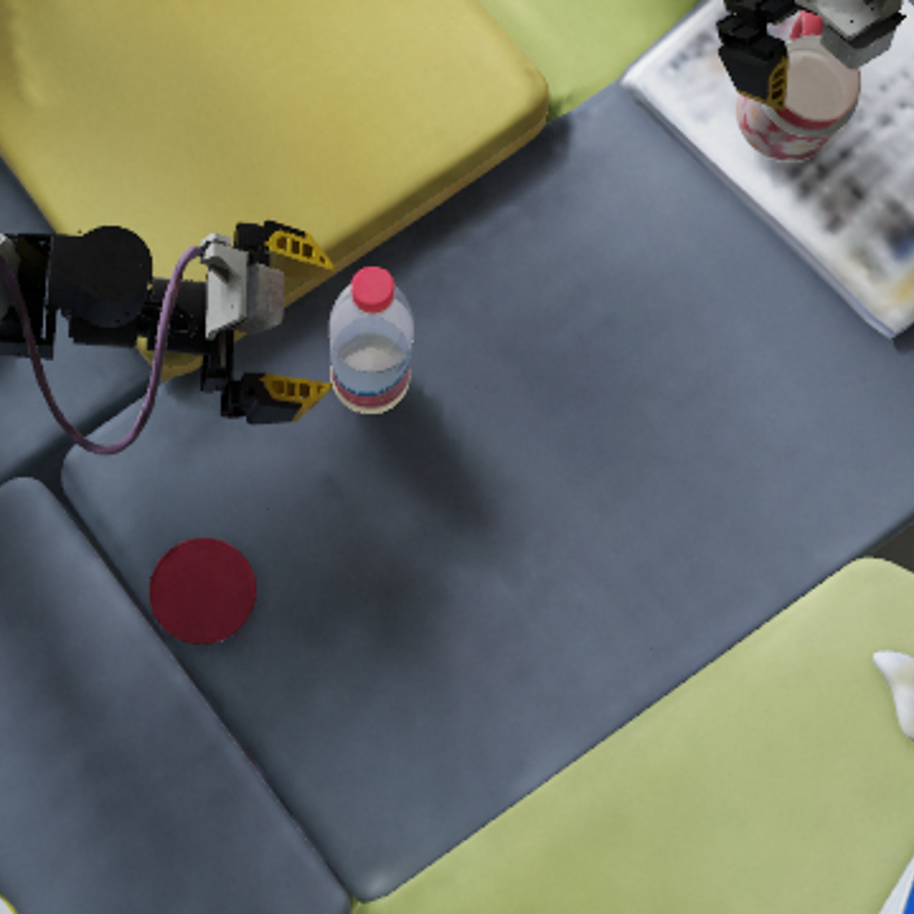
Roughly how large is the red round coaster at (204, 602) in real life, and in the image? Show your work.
True size ≈ 8.9 cm
Edge pixels: (203, 538), (203, 644)
Size in pixels = 644 − 538 = 106 px
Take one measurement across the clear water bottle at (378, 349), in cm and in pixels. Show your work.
True size ≈ 6.3 cm
Edge pixels: (330, 349), (411, 349)
Size in pixels = 411 − 330 = 81 px
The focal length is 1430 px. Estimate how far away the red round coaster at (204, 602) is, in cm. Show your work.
Depth = focal length × true size ÷ size in pixels = 1430 × 8.9 ÷ 106 = 120.1 cm
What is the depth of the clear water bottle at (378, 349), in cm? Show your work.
Depth = focal length × true size ÷ size in pixels = 1430 × 6.3 ÷ 81 = 111.2 cm
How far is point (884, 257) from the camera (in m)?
1.26
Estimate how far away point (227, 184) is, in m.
1.25
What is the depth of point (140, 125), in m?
1.26
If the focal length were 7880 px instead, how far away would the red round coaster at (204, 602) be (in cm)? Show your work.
Depth = focal length × true size ÷ size in pixels = 7880 × 8.9 ÷ 106 = 661.6 cm
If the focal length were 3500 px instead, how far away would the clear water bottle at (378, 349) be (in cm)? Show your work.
Depth = focal length × true size ÷ size in pixels = 3500 × 6.3 ÷ 81 = 272.2 cm
